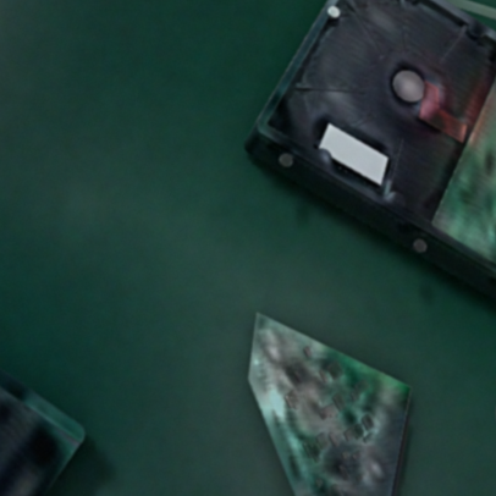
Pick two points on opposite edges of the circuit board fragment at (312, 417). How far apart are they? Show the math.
Actual span ≈ 5.7 cm
Edges: (260, 410), (407, 430)
Span in pixels = √((407 - 260)² + (430 - 410)²) = 148 px
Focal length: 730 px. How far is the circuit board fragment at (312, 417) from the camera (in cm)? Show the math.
Distance = focal length × actual span / span in pixels = 730 × 5.7 / 148 = 28.1 cm
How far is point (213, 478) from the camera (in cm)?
25.9
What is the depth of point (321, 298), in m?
0.288
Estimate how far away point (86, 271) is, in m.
0.269
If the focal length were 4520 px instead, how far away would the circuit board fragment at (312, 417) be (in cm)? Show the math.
Distance = focal length × actual span / span in pixels = 4520 × 5.7 / 148 = 174.1 cm
